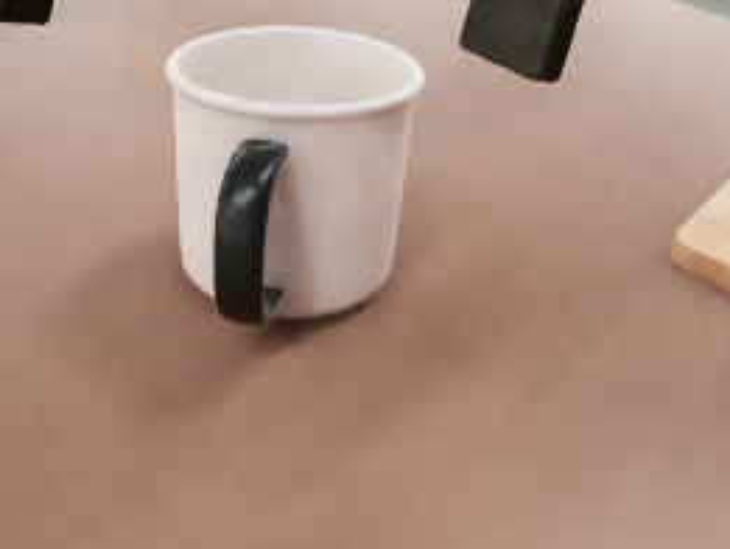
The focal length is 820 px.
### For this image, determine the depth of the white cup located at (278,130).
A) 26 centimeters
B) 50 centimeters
A)

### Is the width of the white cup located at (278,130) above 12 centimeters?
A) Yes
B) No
B)

